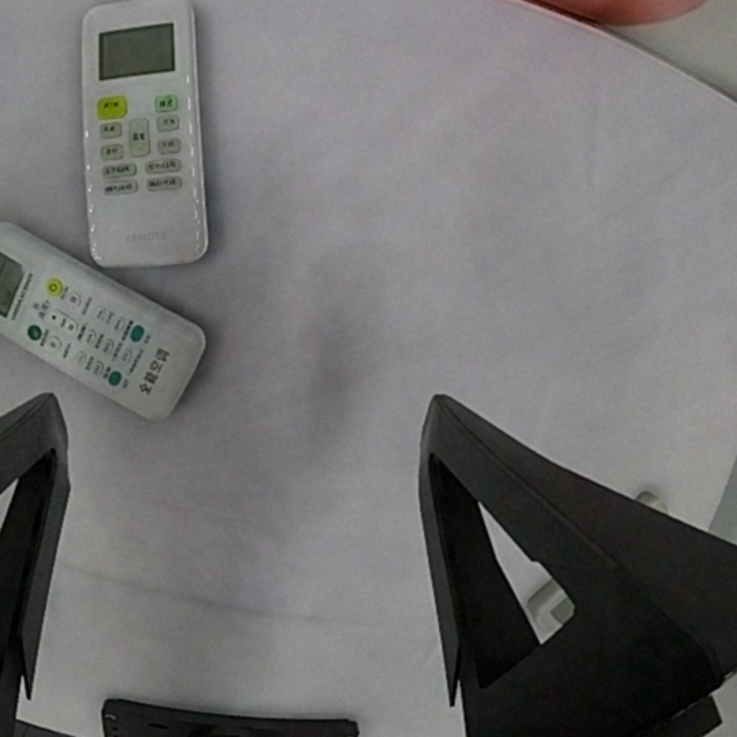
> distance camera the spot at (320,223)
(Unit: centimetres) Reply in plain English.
From where the picture was taken, the spot at (320,223) is about 22.3 cm away.
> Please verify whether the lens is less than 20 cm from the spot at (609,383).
No.
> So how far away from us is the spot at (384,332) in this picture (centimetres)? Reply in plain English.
Relative to the camera, the spot at (384,332) sits at a depth of 24.6 cm.
